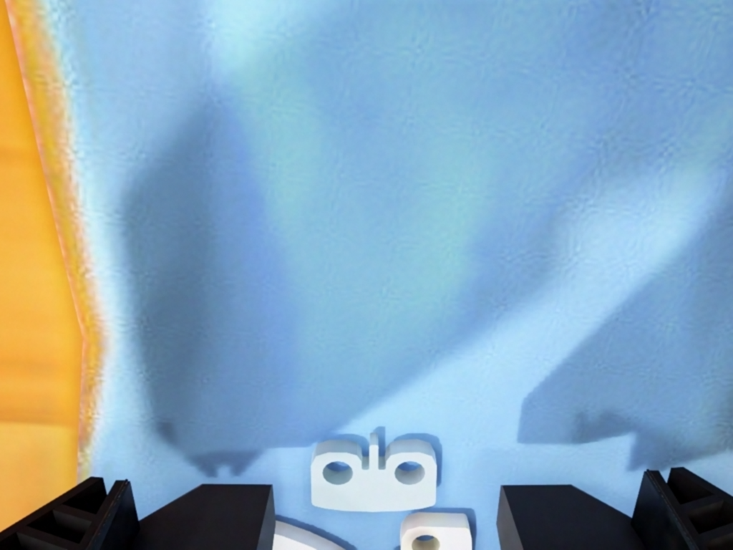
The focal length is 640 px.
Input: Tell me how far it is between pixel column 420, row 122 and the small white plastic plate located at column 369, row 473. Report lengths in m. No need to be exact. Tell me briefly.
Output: Just about 0.05m.
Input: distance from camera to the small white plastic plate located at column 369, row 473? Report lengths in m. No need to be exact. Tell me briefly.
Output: Somewhere near 0.09m.
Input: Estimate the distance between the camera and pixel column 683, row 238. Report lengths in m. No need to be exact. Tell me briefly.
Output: Roughly 0.08m.
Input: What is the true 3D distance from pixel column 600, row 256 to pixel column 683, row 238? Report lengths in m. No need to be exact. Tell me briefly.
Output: Somewhere around 0.01m.
